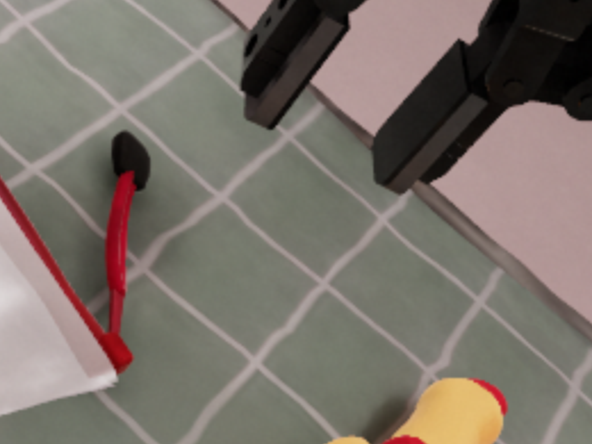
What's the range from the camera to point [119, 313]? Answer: Around 0.397m.
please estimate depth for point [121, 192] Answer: It's roughly 0.428m from the lens.
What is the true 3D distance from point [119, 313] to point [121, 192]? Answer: Looks like 0.043m.
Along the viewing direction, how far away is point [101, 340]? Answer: 0.384m from the camera.
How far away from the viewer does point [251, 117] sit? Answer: It's 0.393m away.
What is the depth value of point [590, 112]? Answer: Roughly 0.390m.
